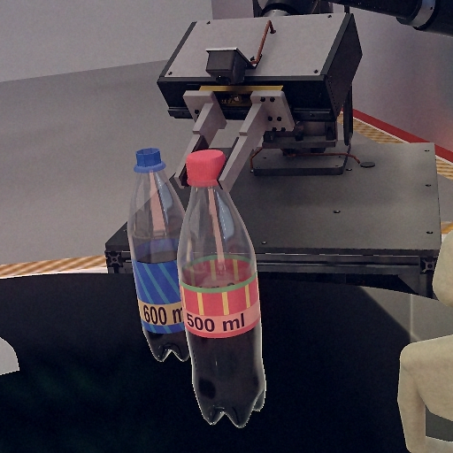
Hey, how wide's the bottle at (233, 313) (cm)?

6.2 centimetres.

How far into the scene is the bottle at (233, 313), counting from the camera (cm)?

54.9 centimetres.

